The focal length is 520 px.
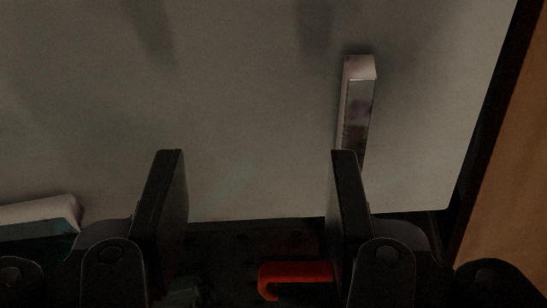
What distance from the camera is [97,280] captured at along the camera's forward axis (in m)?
0.099

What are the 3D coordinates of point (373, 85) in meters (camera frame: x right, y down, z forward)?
(0.031, -0.021, 0.160)

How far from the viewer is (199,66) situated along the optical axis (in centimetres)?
16.8

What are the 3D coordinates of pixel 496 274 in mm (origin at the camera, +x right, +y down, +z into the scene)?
(43, 23, 99)

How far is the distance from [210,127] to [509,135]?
0.198m

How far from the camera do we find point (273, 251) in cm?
26.0

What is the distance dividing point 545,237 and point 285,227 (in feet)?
0.868

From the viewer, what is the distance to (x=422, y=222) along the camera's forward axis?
0.286 meters

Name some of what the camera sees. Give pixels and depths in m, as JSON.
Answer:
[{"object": "bar", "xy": [361, 76], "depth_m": 0.159}]

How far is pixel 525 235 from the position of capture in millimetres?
401

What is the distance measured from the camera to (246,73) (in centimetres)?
17.1

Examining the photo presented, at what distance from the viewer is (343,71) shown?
171mm

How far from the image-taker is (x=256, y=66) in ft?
0.553

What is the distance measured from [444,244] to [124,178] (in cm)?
74.6

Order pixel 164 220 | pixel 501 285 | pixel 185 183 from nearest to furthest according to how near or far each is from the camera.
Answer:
1. pixel 501 285
2. pixel 164 220
3. pixel 185 183

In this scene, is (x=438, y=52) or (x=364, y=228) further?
(x=438, y=52)

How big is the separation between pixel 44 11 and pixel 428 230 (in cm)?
21.7

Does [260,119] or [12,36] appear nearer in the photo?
[12,36]
